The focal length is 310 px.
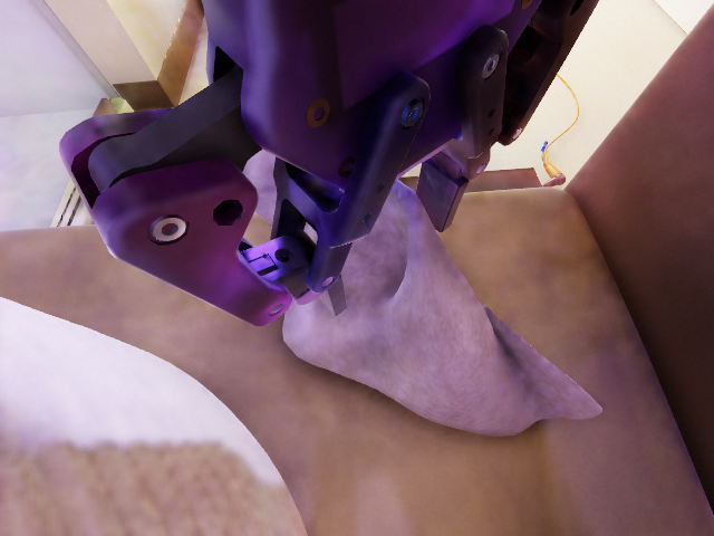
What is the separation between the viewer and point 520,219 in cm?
23.4

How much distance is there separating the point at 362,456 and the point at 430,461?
3.5 centimetres

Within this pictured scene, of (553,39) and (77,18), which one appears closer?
(553,39)

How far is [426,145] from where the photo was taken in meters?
0.086

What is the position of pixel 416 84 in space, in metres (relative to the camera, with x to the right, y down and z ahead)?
(0.011, -0.034, 0.058)

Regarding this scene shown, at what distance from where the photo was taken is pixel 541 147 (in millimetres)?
853

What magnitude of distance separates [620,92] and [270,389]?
131.9cm

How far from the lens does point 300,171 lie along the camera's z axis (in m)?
0.091

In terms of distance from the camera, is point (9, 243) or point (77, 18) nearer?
point (9, 243)

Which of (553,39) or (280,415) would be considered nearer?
(553,39)

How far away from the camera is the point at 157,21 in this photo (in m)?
0.959

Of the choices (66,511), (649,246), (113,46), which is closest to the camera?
(66,511)

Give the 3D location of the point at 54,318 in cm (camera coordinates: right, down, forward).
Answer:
(-10.7, 1.8, 10.8)

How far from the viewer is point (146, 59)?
2.915ft

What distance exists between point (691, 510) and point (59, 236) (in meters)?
0.449

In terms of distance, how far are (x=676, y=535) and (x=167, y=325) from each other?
0.300 metres

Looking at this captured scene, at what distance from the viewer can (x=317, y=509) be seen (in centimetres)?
15.1

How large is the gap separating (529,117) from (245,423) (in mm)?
200

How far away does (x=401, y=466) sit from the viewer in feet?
0.518

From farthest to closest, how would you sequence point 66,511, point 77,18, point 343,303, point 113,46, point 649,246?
point 113,46 > point 77,18 > point 649,246 > point 343,303 > point 66,511

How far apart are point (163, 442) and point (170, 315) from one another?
14.5 cm

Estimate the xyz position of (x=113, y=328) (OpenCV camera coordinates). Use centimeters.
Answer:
(-16.1, 4.0, 20.2)

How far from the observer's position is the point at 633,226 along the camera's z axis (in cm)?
20.0
